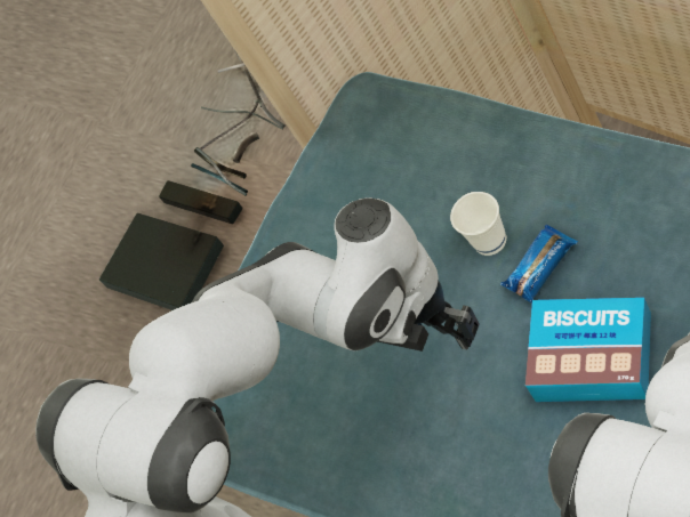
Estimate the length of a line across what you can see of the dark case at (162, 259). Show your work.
Real span ≈ 17.2 cm
Edges: (147, 302), (175, 223)
Span in pixels = √((175 − 147)² + (302 − 223)²) = 84 px
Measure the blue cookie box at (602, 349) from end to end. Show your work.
Real span ≈ 17.2 cm
Edges: (527, 349), (650, 349)
Span in pixels = 650 − 527 = 123 px
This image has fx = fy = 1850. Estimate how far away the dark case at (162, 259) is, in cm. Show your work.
Depth = focal length × real span ÷ span in pixels = 1850 × 17.2 ÷ 84 = 378.8 cm
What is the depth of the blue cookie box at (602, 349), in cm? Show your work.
Depth = focal length × real span ÷ span in pixels = 1850 × 17.2 ÷ 123 = 258.7 cm
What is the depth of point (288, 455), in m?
2.677
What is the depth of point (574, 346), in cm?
259.6
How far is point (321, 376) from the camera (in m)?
2.730
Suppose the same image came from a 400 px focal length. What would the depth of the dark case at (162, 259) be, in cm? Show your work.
Depth = focal length × real span ÷ span in pixels = 400 × 17.2 ÷ 84 = 81.9 cm
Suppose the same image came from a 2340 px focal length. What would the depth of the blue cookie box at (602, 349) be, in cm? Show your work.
Depth = focal length × real span ÷ span in pixels = 2340 × 17.2 ÷ 123 = 327.2 cm
